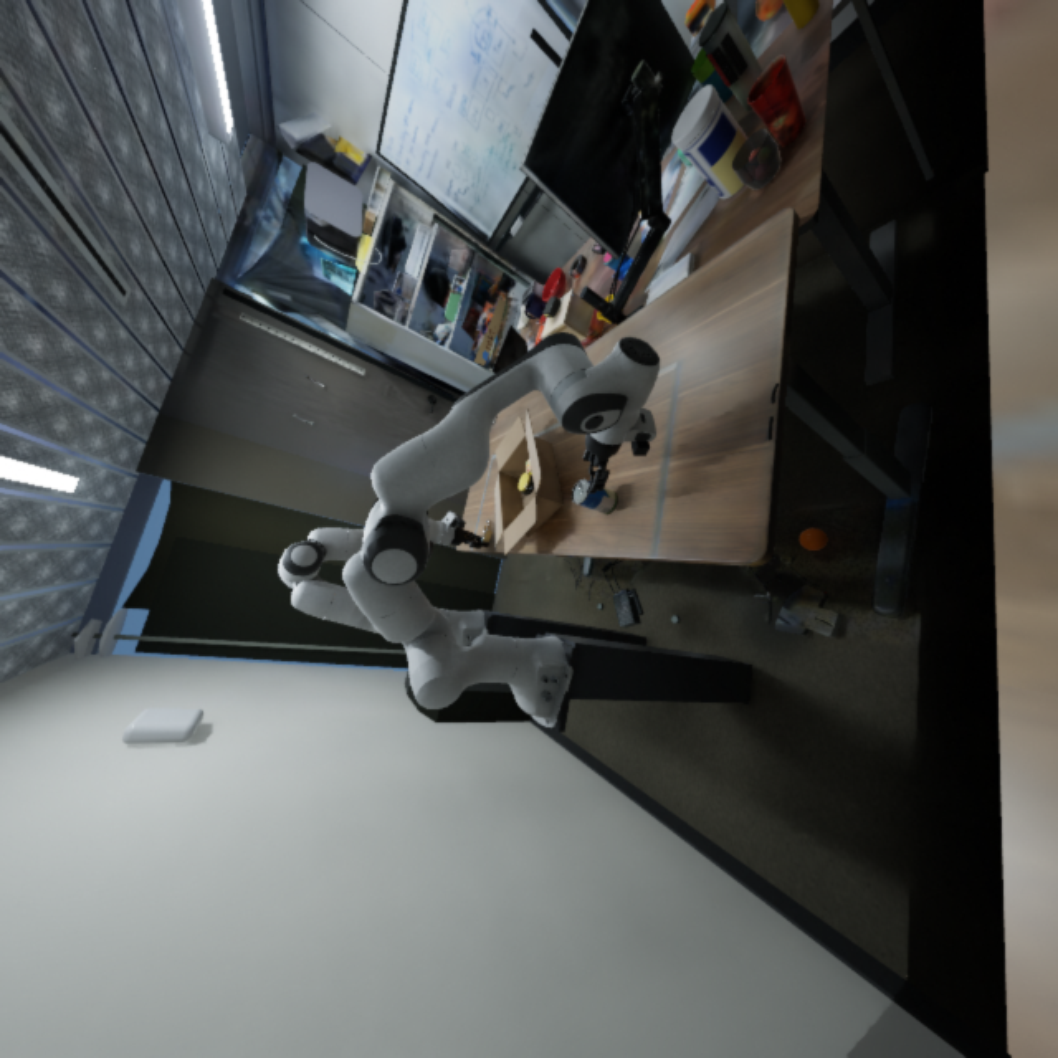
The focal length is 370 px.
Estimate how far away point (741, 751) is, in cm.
134.5
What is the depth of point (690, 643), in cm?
161.6
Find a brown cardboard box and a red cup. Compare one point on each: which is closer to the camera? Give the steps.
Brown cardboard box: at (508, 506), depth: about 132.4 cm
Red cup: at (776, 83), depth: about 78.5 cm
Depths: 78.5 < 132.4
Closer: red cup
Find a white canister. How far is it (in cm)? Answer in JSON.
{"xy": [708, 121], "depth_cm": 85.7}
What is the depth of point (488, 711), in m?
2.126
